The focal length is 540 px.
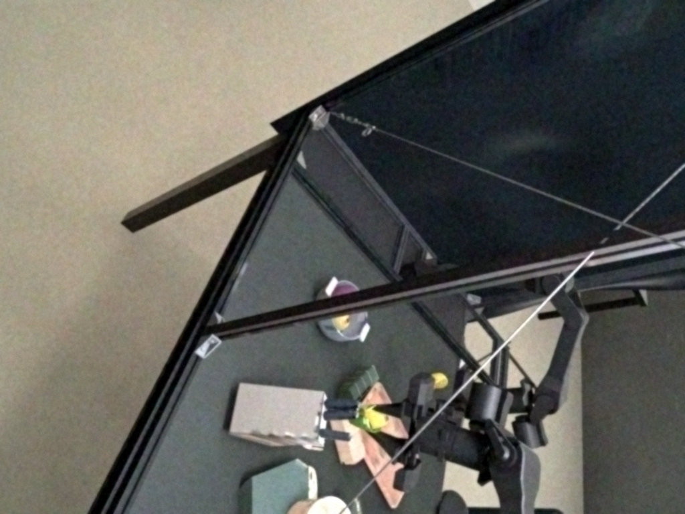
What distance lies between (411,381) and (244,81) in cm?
171.0

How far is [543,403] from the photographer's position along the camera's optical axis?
3.726 ft

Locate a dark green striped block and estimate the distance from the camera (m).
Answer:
[364,385], 1.087 m

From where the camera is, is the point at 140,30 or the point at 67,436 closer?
the point at 67,436

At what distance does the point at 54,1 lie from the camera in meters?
1.639

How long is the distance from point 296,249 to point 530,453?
1.815 feet

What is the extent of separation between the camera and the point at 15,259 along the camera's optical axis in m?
1.387

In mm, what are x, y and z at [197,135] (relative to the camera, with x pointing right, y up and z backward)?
(-523, 436, -1954)

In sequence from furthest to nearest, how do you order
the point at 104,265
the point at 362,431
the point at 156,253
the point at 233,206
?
the point at 233,206
the point at 156,253
the point at 104,265
the point at 362,431

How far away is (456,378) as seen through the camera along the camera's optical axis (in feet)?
4.028

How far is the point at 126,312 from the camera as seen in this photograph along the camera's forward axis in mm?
1590

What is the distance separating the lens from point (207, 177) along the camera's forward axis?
54.85 inches

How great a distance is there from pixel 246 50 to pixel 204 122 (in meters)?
0.471

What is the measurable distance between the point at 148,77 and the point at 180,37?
26.1cm

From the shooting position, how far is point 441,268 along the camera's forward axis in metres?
1.263

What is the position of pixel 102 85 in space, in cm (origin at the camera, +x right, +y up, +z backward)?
(-75.0, 53.7, -170.1)

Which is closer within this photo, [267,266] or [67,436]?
[267,266]

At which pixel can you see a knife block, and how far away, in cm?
(258, 418), 83.5 cm

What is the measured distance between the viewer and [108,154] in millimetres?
1662
